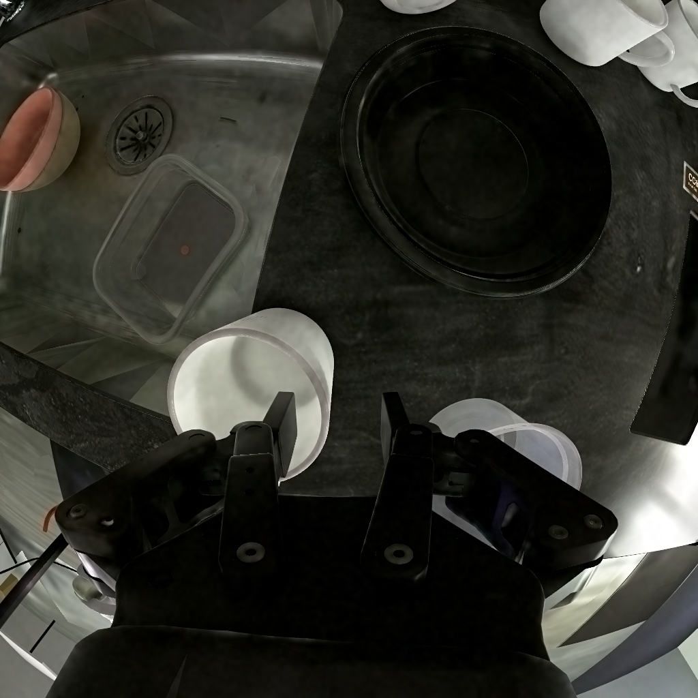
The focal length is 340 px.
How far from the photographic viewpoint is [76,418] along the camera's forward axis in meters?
0.255

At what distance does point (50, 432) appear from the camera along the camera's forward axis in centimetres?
26.2

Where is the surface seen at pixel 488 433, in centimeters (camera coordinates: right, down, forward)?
(4.5, 2.7, 10.1)

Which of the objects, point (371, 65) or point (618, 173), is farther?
point (618, 173)

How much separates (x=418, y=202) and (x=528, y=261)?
8.1cm

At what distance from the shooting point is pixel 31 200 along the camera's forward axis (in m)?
0.330

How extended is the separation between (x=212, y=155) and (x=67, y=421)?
332 mm

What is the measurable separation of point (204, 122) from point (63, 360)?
0.314 m

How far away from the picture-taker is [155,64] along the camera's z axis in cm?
28.4

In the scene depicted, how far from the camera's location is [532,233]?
208mm

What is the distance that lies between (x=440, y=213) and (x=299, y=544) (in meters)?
0.208

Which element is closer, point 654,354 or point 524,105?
point 524,105

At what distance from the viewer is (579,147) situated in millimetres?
168

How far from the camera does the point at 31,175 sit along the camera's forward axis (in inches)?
9.69

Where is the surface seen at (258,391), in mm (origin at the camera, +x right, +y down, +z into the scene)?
(-64, 30, 235)

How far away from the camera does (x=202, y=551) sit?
55mm

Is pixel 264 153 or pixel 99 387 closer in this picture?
pixel 99 387
